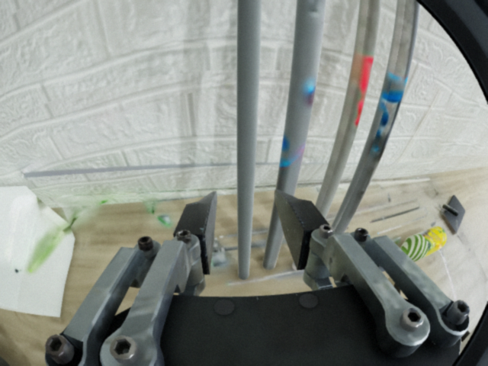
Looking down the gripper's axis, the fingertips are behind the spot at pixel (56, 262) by 9 centimeters.
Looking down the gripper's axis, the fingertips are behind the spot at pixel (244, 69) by 3 centimeters.
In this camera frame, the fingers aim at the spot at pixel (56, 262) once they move down.
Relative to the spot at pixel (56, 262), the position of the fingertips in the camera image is higher.
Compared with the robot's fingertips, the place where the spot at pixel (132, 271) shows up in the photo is lower.
